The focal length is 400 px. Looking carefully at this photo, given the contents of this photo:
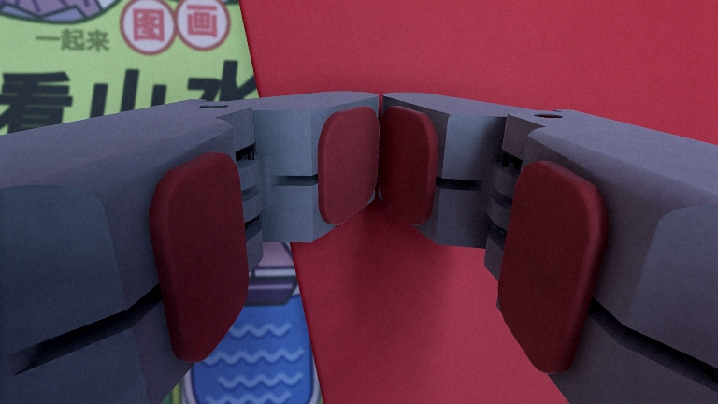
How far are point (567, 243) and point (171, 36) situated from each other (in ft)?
0.468

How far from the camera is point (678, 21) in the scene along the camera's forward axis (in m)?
0.161

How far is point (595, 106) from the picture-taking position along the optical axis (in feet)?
0.516

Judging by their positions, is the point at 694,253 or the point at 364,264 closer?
the point at 694,253

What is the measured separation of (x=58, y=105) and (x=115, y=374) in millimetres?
128

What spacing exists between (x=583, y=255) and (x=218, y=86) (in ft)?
0.425

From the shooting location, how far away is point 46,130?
5.9cm

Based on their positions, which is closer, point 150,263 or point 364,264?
point 150,263

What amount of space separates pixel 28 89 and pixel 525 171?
0.530 feet

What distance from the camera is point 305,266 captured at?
0.473ft

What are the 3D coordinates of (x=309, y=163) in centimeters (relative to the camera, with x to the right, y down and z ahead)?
(-1.2, -0.9, 9.6)

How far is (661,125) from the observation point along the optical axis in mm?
161

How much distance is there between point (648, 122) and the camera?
0.161 m

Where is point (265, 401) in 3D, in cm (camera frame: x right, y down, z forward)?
(-3.5, 7.4, 14.7)

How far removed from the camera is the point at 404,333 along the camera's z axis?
15.0cm

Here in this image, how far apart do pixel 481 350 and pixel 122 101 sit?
0.529 feet

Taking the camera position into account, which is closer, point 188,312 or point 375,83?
point 188,312

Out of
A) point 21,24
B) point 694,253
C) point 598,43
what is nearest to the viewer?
point 694,253

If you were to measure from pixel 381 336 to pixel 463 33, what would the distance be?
0.118m

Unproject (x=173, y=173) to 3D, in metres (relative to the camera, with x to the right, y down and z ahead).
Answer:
(-0.024, -0.004, 0.052)

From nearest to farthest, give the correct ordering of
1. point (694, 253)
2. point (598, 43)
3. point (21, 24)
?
point (694, 253), point (21, 24), point (598, 43)

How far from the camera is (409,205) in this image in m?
0.110

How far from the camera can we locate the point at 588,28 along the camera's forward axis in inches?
6.14
